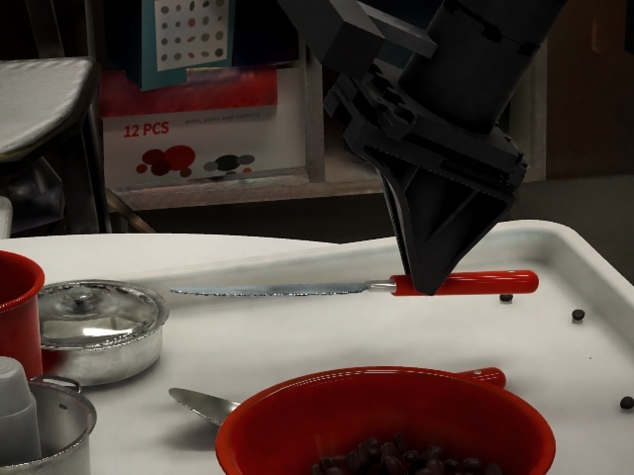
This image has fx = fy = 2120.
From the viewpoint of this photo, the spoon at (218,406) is 116.0 centimetres away.
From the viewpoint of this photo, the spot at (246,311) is 129.8 centimetres away.
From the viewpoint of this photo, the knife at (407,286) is 118.0 centimetres away.
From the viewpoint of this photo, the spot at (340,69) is 106.0 centimetres away.
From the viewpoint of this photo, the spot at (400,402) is 108.9 centimetres away.
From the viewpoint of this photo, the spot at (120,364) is 120.0 centimetres away.
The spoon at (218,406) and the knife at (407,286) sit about 12.4 centimetres from each other.
